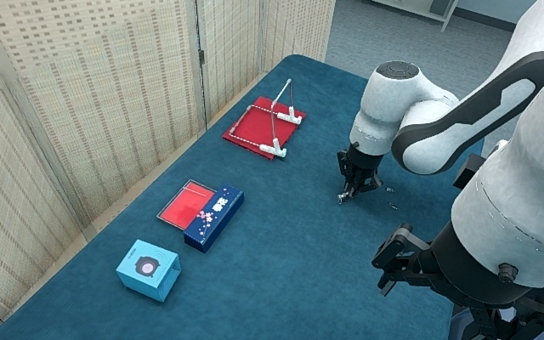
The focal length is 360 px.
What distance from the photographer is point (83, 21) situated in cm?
83.8

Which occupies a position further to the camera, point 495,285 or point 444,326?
point 444,326

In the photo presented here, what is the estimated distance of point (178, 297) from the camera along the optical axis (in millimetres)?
686

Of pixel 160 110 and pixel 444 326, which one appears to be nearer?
pixel 444 326

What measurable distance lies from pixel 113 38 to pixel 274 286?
718 mm

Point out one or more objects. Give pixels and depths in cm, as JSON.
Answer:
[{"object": "light blue box", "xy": [155, 280], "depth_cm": 63.3}, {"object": "dark blue box", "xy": [217, 215], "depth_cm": 77.7}]

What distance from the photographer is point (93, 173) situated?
1138 mm

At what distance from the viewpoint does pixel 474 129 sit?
526 mm

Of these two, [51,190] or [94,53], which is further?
[51,190]

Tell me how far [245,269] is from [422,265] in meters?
0.462

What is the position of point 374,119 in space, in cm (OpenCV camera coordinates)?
(19.0, -9.4, 66.4)

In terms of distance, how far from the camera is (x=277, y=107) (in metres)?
1.096

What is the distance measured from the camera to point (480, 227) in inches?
9.63

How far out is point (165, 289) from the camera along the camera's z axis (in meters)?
0.674

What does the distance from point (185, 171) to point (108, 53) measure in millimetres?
364

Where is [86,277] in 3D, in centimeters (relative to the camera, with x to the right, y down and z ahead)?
(-36.0, 20.9, 69.4)

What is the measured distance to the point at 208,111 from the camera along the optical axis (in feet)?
4.120

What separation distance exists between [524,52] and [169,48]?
0.837m
